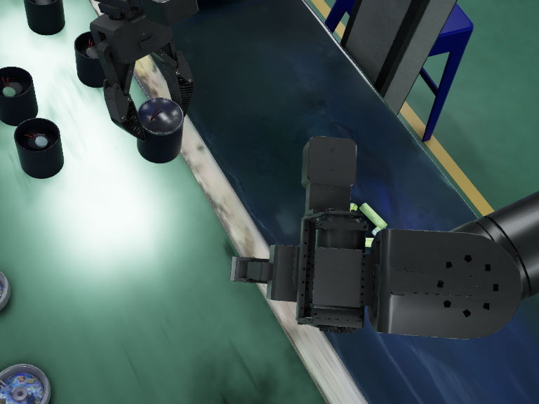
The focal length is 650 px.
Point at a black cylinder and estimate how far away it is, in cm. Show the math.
Pixel: (163, 146)
Endpoints: (160, 97), (160, 163)
Size in pixels = 163 - 97 = 66 px
Real size: about 9.1 cm
Distance = focal length * real size / size in pixels = 650 * 9.1 / 66 = 89.6 cm
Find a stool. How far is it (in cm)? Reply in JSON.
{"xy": [456, 24], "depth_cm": 177.6}
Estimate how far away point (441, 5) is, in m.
1.099
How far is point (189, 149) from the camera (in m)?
1.041
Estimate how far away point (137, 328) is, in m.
0.875
